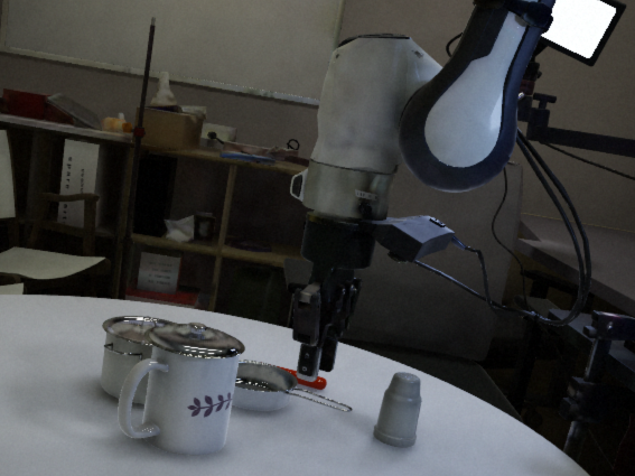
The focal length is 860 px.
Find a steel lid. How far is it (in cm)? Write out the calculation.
Pixel: (226, 345)
Endpoints: (147, 340), (239, 340)
Size in the image = 239 − 147 = 92 px
Real size ≈ 8.9 cm
Distance = focal length × real size ÷ size in the image = 860 × 8.9 ÷ 92 = 83.2 cm
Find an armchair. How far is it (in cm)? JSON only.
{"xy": [59, 267], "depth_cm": 278.5}
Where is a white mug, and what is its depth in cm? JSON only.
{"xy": [177, 394], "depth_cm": 77.7}
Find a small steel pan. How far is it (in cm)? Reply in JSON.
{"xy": [270, 394], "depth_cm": 92.2}
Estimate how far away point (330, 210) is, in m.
0.85
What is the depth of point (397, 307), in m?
2.22
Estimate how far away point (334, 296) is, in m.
0.88
